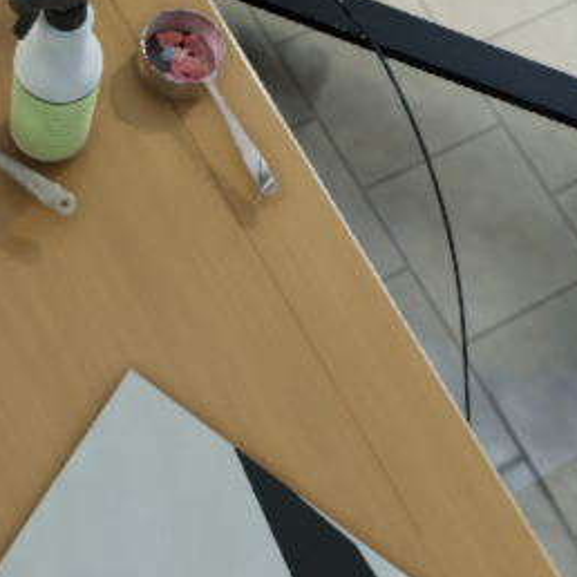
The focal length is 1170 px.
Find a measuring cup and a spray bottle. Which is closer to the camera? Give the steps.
Measuring cup: at (153, 77), depth ≈ 99.4 cm
Spray bottle: at (63, 74), depth ≈ 84.8 cm
Compare the depths: 84.8 < 99.4
Closer to the camera: spray bottle
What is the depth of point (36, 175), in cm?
93.2
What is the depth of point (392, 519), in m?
0.904
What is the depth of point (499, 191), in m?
2.035
